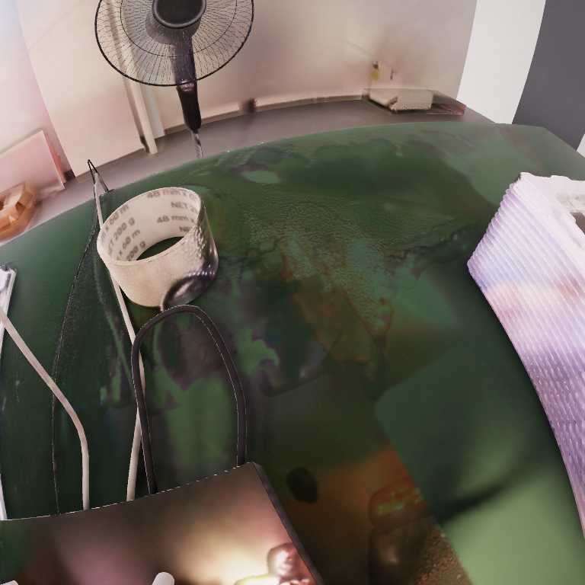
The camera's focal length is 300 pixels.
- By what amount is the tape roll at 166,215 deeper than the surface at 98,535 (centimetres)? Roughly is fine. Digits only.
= 16
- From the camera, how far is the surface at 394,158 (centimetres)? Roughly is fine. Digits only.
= 36
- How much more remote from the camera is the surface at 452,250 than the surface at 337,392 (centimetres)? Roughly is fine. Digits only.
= 8
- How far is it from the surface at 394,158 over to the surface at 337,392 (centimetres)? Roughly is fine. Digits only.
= 32
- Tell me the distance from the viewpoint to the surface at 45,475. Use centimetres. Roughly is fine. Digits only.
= 13
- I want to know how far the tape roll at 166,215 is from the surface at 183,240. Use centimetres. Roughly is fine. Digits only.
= 8
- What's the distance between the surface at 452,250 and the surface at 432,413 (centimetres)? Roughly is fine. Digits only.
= 16
